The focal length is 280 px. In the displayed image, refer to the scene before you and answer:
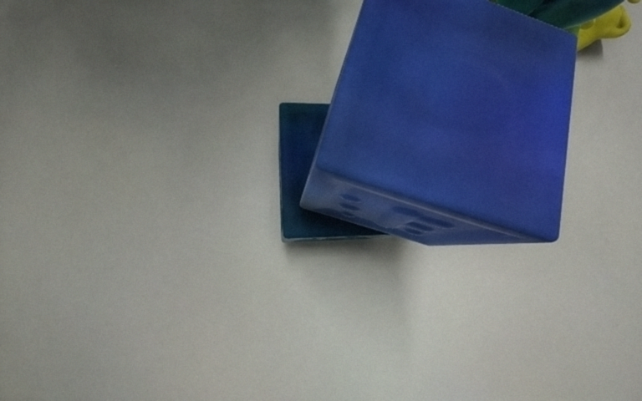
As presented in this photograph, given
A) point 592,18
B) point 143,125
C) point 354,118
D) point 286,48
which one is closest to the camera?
point 354,118

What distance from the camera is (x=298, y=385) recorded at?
0.144 m

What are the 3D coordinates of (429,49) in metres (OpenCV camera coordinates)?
(0.024, -0.034, 0.064)

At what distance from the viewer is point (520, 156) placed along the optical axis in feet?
0.204

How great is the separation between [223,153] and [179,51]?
68mm

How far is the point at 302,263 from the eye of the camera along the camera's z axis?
0.156m

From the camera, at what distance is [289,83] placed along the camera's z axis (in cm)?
17.4

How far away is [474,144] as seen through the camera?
61mm

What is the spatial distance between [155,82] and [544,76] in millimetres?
180

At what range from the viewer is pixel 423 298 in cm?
16.2

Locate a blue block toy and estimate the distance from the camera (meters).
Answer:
(430,119), 0.060 meters

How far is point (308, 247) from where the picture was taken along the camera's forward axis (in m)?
0.158

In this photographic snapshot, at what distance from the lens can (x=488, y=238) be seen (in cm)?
7.2

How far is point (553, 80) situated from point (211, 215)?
0.485 ft

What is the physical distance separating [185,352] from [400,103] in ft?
0.493

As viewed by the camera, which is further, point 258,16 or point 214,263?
point 258,16

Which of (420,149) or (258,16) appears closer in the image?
(420,149)

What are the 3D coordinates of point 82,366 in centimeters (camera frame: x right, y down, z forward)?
(-11.2, 7.8, 13.3)
